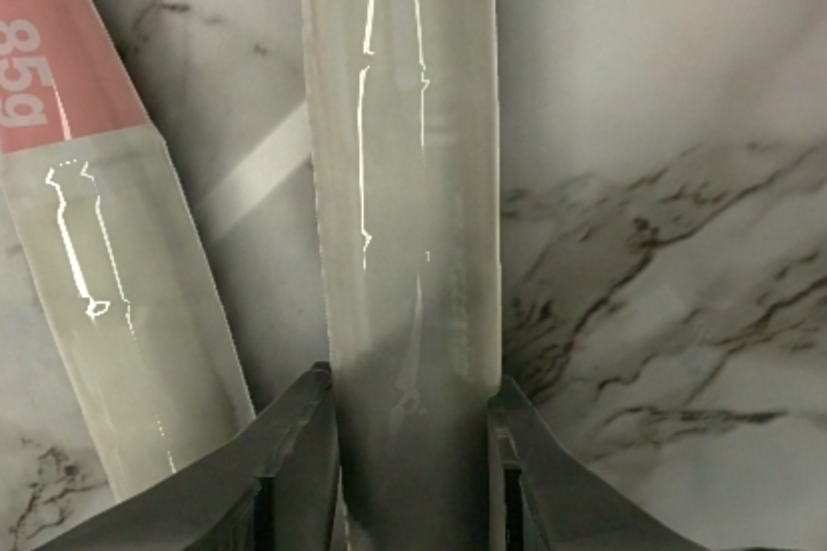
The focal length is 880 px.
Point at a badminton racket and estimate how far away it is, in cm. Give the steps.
Pixel: (52, 62)
Endpoints: (14, 222), (173, 167)
Size in the image = √((173 - 14)² + (222 - 167)²) = 168 px
True size ≈ 2.5 cm
Distance = focal length × true size / size in the image = 880 × 2.5 / 168 = 13.1 cm
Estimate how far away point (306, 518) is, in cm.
12.1
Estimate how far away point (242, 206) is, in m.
0.15
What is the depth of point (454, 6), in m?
0.11
